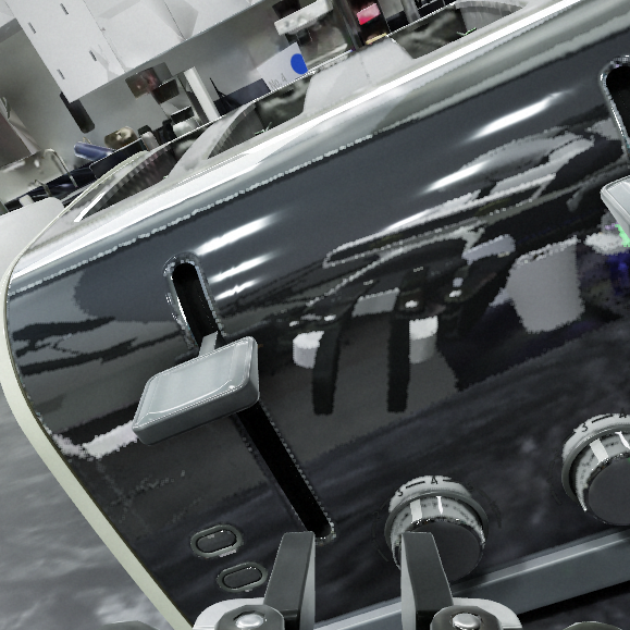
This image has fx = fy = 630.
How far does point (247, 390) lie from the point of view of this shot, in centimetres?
14.7
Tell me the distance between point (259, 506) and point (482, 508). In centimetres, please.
6.8
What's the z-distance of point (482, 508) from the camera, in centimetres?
18.9
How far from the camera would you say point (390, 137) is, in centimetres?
16.6
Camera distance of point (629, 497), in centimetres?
17.3
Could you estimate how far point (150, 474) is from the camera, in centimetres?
19.1
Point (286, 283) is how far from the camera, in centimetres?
16.9
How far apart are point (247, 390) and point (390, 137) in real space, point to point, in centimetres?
7.5
